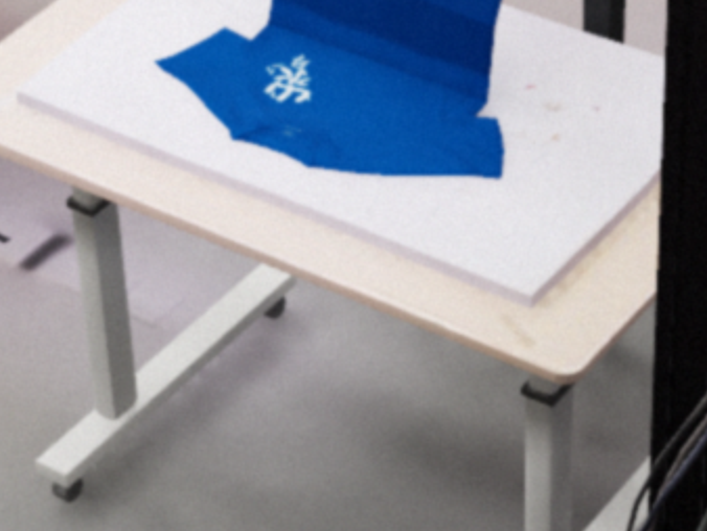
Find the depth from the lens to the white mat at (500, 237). 3.49 m
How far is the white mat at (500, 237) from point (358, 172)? 0.22 m
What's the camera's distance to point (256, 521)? 4.10 m
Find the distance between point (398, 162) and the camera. 3.61 m
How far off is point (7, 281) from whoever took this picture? 4.55 m
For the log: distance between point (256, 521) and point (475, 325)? 0.81 m
